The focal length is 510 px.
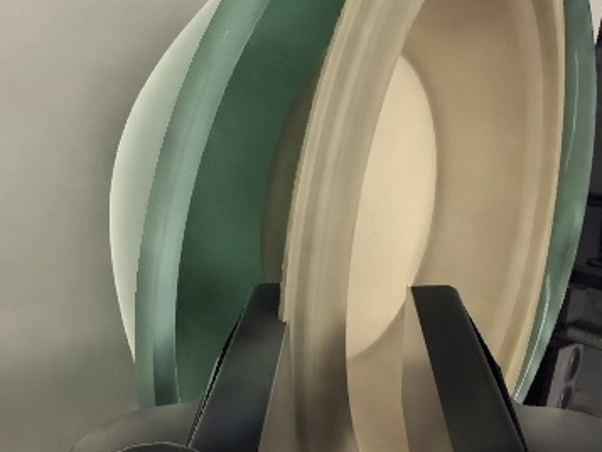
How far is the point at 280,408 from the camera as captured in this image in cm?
5.5

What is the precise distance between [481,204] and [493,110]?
3.4 centimetres

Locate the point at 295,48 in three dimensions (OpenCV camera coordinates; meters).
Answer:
(-0.001, -0.058, 0.167)

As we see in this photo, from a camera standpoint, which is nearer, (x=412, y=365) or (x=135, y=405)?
(x=412, y=365)

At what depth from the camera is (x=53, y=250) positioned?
14.2 cm

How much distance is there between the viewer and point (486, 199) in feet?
0.589

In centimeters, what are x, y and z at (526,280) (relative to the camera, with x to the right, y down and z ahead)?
(8.1, 2.0, 17.6)

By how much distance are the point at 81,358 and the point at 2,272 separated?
34 mm

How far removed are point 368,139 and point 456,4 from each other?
8.2 centimetres

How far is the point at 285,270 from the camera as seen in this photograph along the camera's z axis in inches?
2.45

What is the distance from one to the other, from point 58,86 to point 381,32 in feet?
0.326

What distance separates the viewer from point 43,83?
0.132 meters

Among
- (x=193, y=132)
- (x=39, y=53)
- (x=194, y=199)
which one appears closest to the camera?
(x=193, y=132)

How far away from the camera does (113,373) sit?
0.530 feet

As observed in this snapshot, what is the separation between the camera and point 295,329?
0.064 meters

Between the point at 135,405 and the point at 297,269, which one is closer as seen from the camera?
the point at 297,269

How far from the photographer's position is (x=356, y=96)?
0.064 m

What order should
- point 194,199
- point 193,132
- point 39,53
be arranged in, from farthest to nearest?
point 194,199 → point 39,53 → point 193,132

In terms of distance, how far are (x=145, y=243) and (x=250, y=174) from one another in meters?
0.117

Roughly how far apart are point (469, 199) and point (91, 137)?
0.405ft

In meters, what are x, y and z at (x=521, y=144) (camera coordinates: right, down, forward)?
(0.076, -0.028, 0.170)

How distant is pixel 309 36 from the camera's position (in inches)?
6.39

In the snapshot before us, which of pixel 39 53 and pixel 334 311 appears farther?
pixel 39 53
